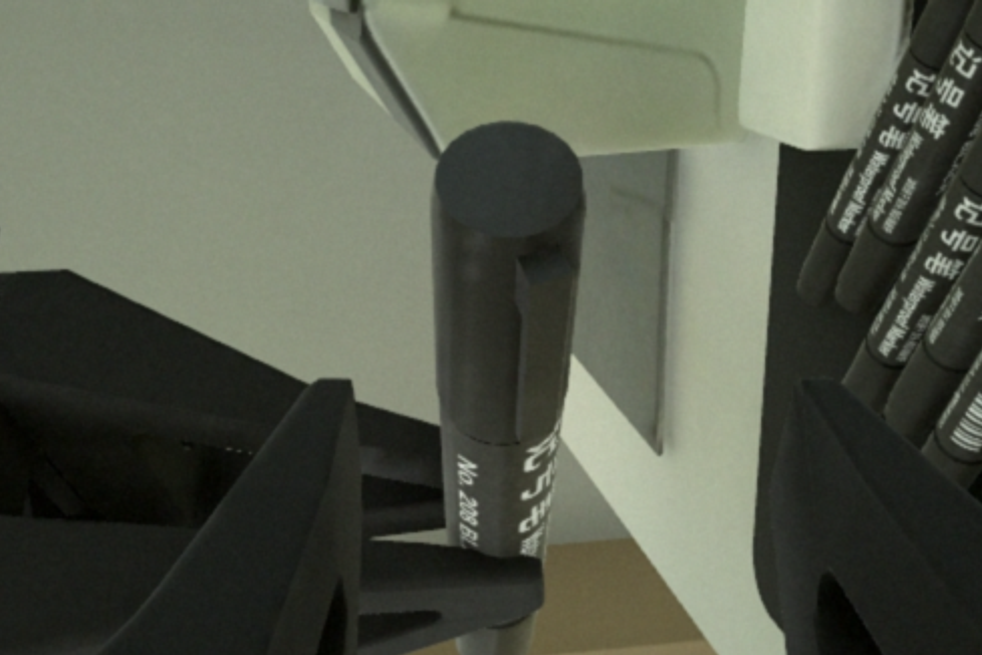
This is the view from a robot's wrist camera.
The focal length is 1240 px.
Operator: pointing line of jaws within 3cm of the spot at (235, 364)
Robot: no
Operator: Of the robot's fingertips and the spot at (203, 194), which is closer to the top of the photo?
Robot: the spot at (203, 194)
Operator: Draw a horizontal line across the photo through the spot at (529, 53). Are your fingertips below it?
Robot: yes
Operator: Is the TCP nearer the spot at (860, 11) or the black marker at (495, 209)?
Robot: the black marker at (495, 209)
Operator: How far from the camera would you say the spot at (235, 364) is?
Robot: 17.6cm
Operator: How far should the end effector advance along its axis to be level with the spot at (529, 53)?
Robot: 31.4cm
